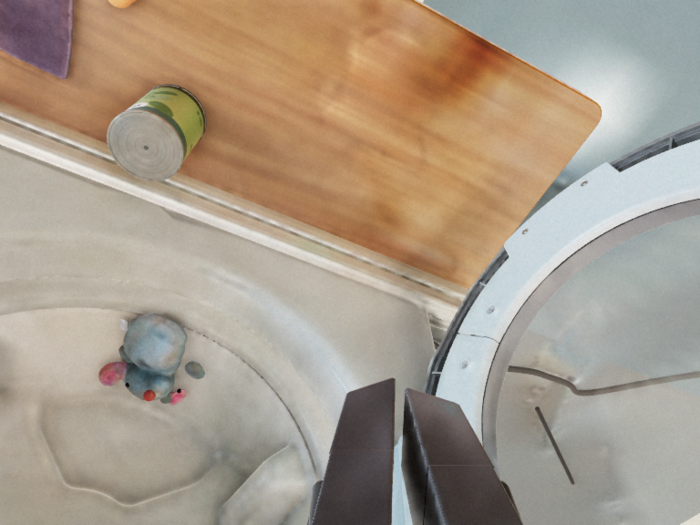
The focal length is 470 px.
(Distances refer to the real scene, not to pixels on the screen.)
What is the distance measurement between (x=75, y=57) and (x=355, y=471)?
326mm

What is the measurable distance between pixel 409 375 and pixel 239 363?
0.357ft

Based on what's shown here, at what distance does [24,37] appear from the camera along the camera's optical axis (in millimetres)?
290

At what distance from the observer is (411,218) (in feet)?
1.21

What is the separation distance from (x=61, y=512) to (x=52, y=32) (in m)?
0.28

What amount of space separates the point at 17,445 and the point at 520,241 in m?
0.30

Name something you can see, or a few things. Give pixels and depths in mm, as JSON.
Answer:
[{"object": "blue grey plush mouse", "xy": [155, 345], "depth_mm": 281}, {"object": "green can", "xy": [151, 124], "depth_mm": 270}]

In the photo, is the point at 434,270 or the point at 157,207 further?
the point at 434,270

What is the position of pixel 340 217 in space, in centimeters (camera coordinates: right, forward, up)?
(-0.7, 36.9, 3.5)

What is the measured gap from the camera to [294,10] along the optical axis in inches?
11.30

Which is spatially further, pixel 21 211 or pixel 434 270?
pixel 434 270

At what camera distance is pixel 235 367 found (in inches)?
12.00

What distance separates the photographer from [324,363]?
11.15 inches

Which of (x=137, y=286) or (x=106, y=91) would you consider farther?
(x=106, y=91)

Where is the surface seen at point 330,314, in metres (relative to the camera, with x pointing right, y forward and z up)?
(-0.013, 0.310, -0.034)

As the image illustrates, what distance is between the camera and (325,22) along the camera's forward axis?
11.44 inches

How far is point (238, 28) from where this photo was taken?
293mm

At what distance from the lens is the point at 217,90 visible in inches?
12.36
